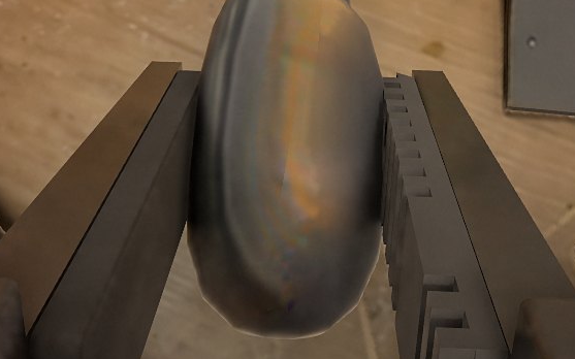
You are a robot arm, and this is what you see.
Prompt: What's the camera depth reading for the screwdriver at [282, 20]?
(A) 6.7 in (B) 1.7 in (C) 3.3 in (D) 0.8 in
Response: (C) 3.3 in

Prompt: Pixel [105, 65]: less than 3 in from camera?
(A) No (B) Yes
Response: (A) No

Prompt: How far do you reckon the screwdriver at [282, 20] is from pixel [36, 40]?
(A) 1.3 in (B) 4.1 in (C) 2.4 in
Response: (B) 4.1 in

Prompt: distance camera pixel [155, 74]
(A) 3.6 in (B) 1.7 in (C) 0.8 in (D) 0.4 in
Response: (A) 3.6 in

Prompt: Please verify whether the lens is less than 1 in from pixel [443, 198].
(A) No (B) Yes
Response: (A) No

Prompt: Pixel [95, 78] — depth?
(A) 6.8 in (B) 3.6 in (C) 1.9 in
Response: (A) 6.8 in

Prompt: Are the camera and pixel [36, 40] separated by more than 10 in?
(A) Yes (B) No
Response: (B) No

